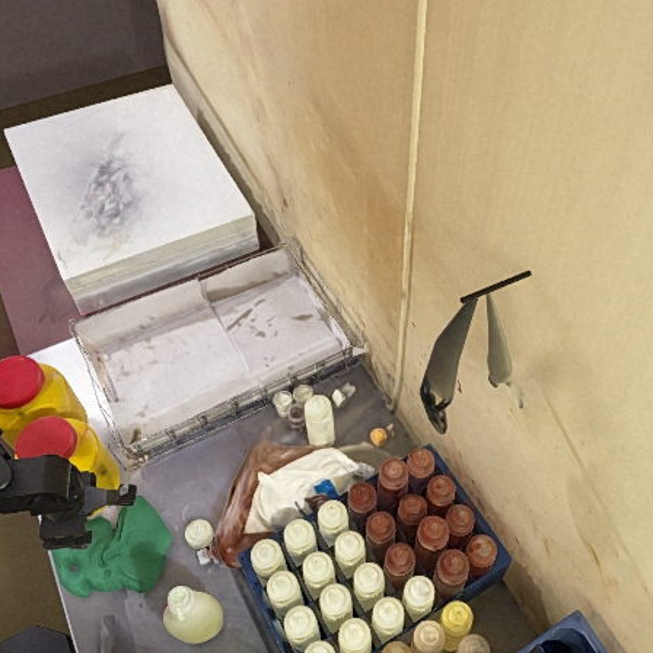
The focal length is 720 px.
Query: Roughly how far is the pale green bottle located at (190, 626) from the white square block located at (107, 190) in the actual scene? Round it.
Result: About 123cm apart.
Query: Can the hand, opened 96cm, get around the white square block located at (107, 190)?
Result: Yes.
Query: From where this photo was taken, how far away is the paper-lined wire tray located at (263, 347)? Round it.
Result: 175cm.
